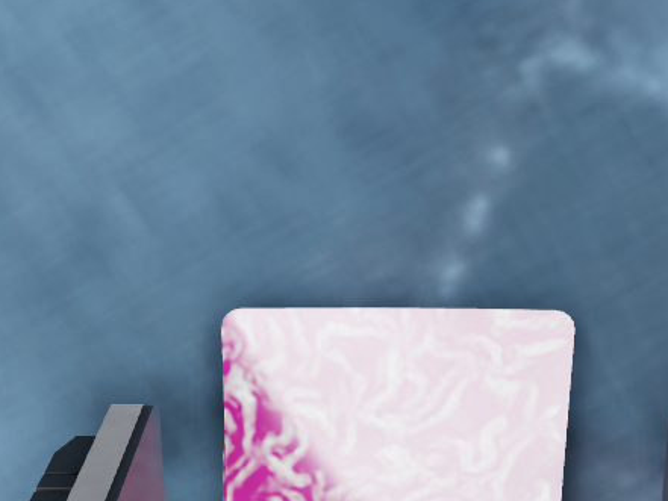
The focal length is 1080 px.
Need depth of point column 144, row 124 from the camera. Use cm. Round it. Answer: ~17 cm
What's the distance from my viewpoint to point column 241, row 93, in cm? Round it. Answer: ~17 cm
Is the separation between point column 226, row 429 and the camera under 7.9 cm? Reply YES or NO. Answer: NO
